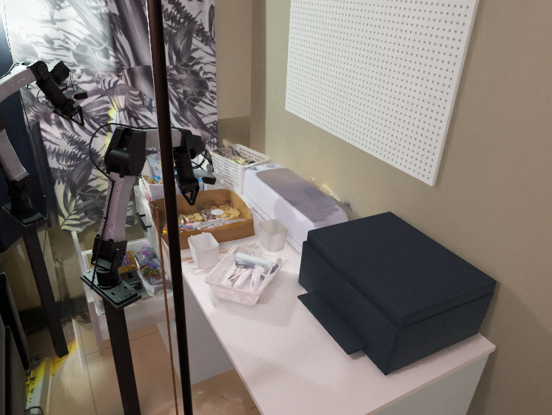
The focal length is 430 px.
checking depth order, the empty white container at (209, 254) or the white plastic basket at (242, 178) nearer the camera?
empty white container
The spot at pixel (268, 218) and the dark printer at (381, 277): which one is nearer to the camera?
dark printer at (381, 277)
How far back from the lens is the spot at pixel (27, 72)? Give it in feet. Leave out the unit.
4.8
